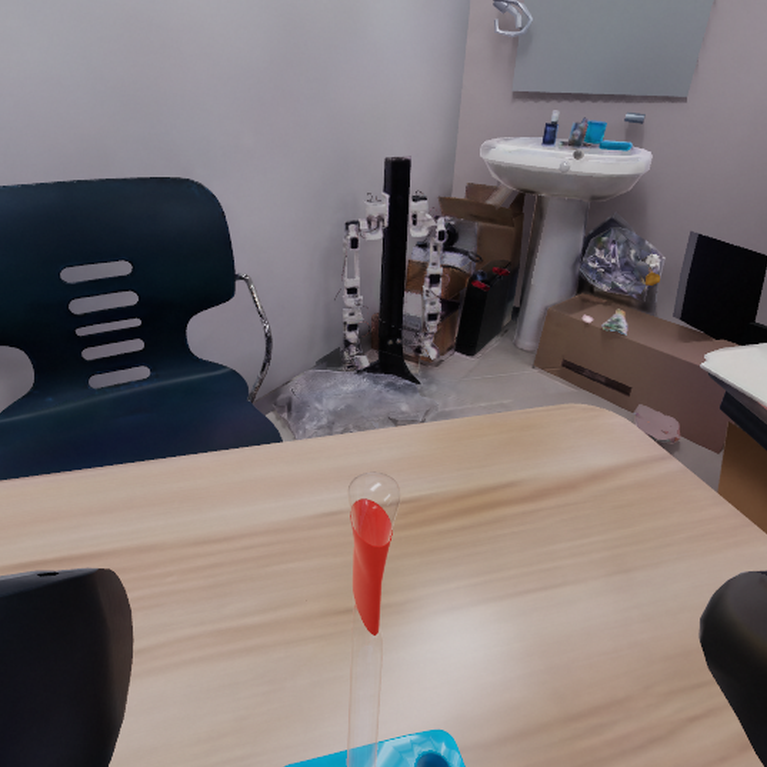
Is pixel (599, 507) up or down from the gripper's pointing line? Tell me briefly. Go down.
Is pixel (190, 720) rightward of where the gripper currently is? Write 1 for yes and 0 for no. 0
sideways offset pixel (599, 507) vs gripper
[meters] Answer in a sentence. In the left-right direction, pixel (599, 507) is displaced from the claw by 0.14 m right.
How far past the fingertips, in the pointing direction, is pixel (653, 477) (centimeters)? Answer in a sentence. The remaining forward travel before the fingers are even with pixel (653, 477) is 27 cm.
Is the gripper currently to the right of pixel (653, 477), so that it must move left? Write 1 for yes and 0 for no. 0
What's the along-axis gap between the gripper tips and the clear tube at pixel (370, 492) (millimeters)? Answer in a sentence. The gripper's remaining advance to be level with the clear tube at pixel (370, 492) is 24 mm.
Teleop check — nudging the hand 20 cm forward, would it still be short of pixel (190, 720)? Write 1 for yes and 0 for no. 0
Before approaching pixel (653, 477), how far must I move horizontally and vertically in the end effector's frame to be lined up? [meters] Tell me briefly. Move 0.19 m right and 0.08 m down.
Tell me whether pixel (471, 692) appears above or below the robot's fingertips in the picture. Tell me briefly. In the picture, pixel (471, 692) is below the robot's fingertips.
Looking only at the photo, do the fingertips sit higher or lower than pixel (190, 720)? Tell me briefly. In the photo, the fingertips appear higher than pixel (190, 720).
